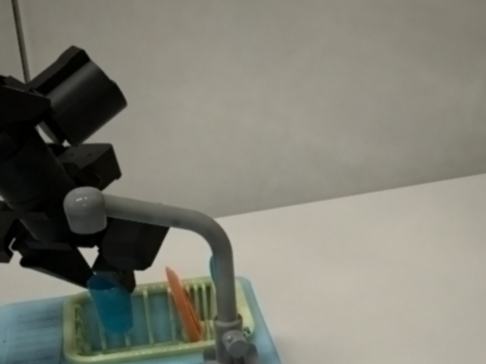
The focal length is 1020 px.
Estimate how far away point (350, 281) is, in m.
1.289
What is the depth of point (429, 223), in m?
1.443
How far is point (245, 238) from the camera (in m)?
1.413
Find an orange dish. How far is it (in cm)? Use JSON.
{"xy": [182, 302], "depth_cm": 97.2}
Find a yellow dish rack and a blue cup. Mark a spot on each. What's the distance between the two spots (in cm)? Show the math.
Yellow dish rack: at (161, 350), depth: about 94.5 cm
Blue cup: at (122, 310), depth: about 97.6 cm
Offset across the image: about 5.5 cm
Depth offset = 97.6 - 94.5 = 3.1 cm
Total distance = sqrt(offset across the image^2 + depth offset^2) = sqrt(5.5^2 + 3.1^2) = 6.3 cm
